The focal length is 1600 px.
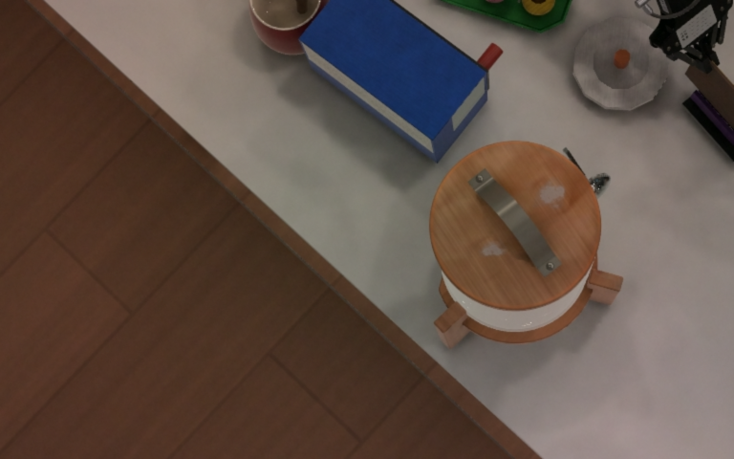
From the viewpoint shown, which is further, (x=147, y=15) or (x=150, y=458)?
(x=150, y=458)

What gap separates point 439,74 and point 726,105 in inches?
12.06

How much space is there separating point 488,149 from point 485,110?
340mm

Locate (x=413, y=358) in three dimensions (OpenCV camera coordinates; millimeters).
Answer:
(71, 198, 2458)

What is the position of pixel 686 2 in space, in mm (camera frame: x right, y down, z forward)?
(316, -225, 1582)

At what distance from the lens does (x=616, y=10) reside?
176.2cm

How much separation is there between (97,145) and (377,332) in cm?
54.7

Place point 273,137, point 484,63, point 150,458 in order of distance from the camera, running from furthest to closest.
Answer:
point 150,458
point 273,137
point 484,63

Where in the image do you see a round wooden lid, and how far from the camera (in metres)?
(524, 229), 1.382 metres

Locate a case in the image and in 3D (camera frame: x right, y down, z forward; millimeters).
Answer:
(413, 98), at (48, -134, 1645)

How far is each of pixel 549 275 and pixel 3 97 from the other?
1426 mm

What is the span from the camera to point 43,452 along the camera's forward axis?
2.48 metres

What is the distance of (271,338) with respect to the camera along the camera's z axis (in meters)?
2.48

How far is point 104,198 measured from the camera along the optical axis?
2.54m

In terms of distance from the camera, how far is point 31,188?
8.386 ft

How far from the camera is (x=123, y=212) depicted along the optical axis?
2.54m

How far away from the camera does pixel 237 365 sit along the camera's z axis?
248.0 centimetres

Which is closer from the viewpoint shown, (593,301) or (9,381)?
(593,301)

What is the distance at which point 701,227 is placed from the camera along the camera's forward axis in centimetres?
171.4
